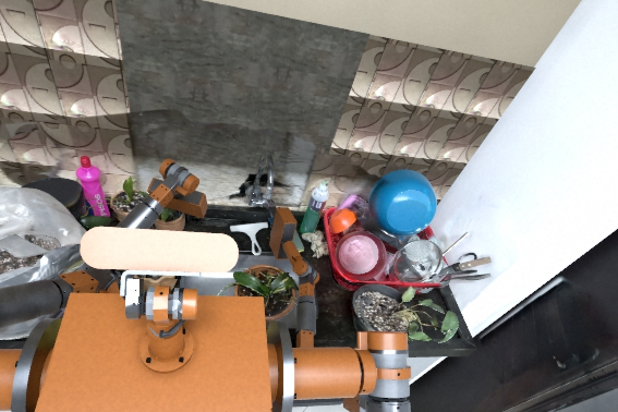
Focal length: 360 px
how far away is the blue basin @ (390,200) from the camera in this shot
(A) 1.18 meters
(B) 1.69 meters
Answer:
(A)
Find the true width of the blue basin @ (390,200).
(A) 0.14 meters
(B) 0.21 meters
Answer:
(B)
